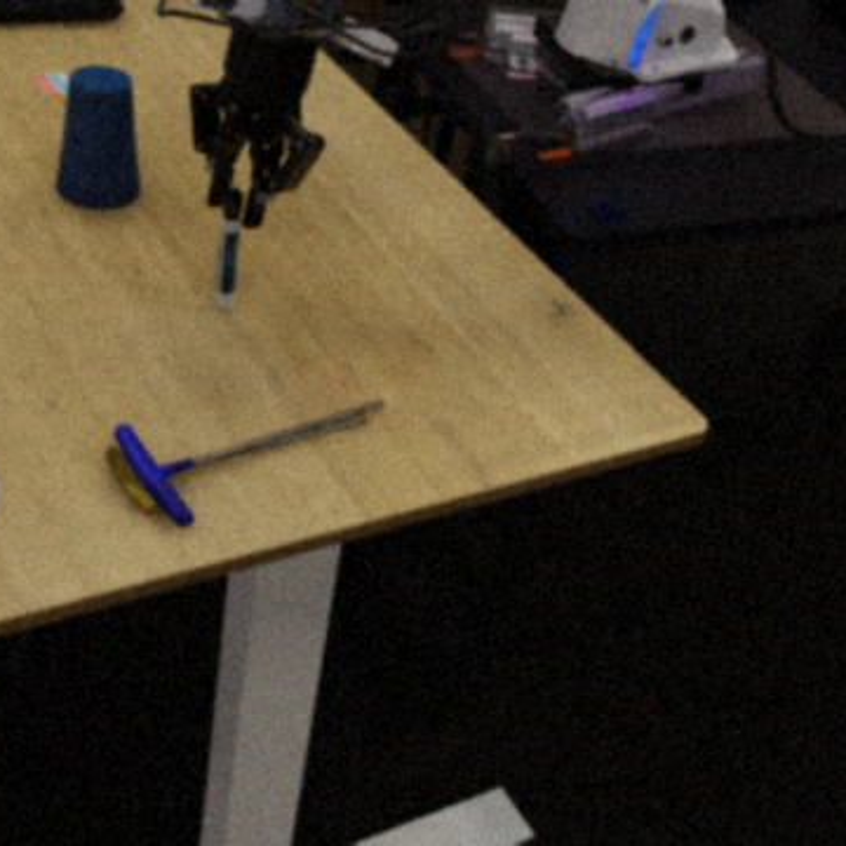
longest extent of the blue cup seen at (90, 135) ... 0.14 metres
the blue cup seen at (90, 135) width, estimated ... 0.07 metres
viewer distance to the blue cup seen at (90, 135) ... 1.42 metres
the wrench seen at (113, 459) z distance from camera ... 1.16 metres
